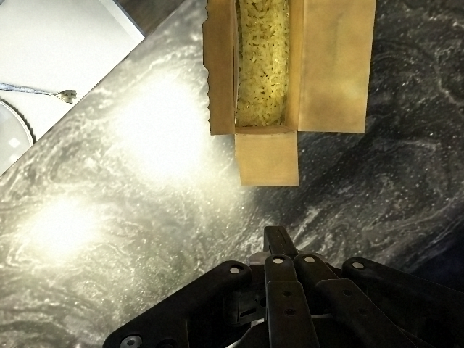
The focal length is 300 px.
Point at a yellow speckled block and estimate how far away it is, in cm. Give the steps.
Position in the image: (243, 122)
Endpoints: (240, 114), (261, 115)
Apparent size = sqrt((261 - 240)^2 + (115 - 114)^2) = 21 px
Physical size ≈ 1.8 cm
Depth = focal length * physical size / apparent size = 300 * 1.8 / 21 = 25.7 cm
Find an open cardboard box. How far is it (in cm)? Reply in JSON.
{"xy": [326, 48], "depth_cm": 18.2}
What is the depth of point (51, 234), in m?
0.343
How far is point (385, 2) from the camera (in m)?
0.303
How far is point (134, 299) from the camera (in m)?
0.366
